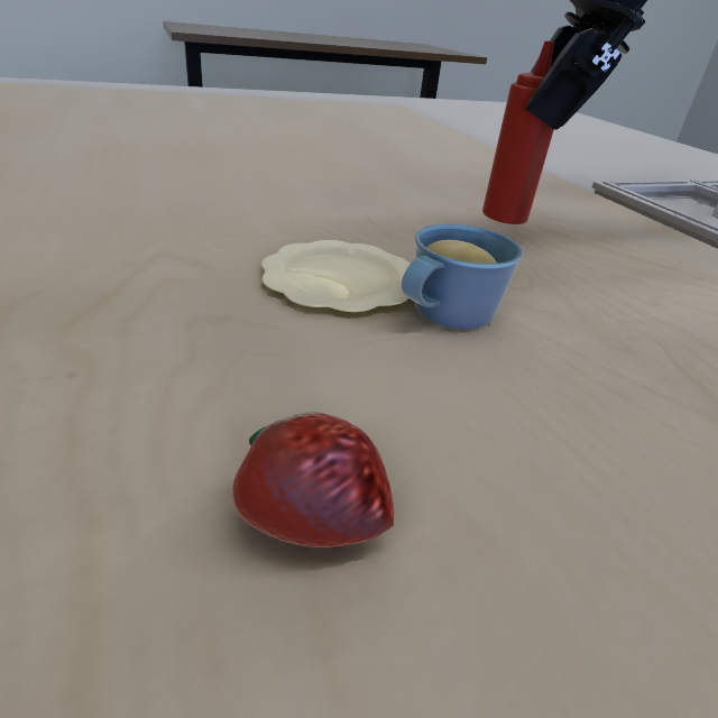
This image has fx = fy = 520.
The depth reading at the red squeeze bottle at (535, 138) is 13in.
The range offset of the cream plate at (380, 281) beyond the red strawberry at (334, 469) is 7in.
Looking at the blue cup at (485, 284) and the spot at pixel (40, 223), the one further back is the spot at pixel (40, 223).
